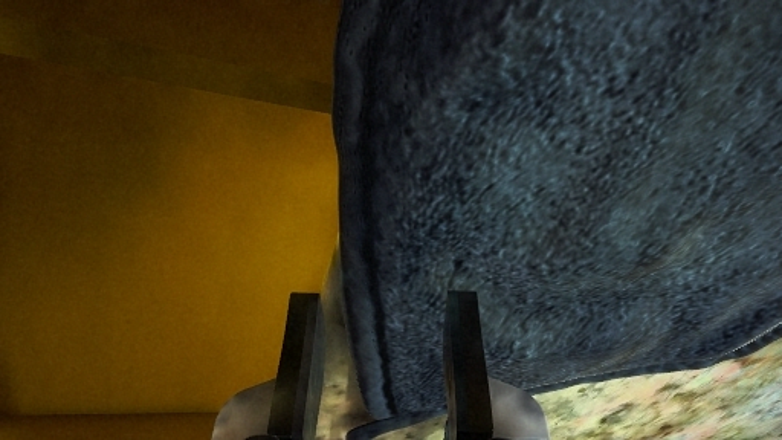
| lateral gap from the jaws to point (312, 139) | Left by 47 millimeters |
| gripper tip distance to point (139, 191) | 243 millimeters |
| depth of point (312, 139) | 316 millimeters |
| point (71, 396) fingertip range | 438 millimeters |
